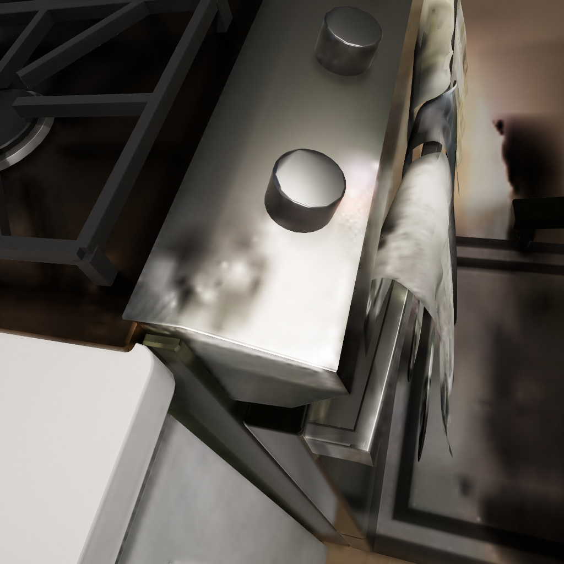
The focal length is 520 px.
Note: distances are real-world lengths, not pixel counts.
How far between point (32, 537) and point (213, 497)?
184mm

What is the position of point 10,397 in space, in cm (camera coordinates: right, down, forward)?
(-13.7, 5.9, 26.3)

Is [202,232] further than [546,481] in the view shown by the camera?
No

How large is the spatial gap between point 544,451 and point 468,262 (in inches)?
18.47

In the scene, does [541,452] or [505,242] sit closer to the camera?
[541,452]

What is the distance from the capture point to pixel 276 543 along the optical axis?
0.573 metres

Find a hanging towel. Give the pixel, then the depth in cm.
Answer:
[404,244], 40.5 cm

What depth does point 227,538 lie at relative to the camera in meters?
0.425

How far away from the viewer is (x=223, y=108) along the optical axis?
34.3cm

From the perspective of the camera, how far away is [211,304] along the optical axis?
26.5 centimetres

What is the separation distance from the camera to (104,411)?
24.7cm

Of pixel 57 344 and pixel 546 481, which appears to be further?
pixel 546 481

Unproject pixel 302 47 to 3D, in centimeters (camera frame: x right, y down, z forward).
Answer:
(1.4, -16.7, 36.8)

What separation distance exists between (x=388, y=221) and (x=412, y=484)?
78.4 cm

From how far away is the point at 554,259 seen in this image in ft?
4.084

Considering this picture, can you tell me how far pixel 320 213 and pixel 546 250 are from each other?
116.5 centimetres

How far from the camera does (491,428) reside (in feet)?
3.508

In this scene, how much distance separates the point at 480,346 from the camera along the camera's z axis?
116.8cm
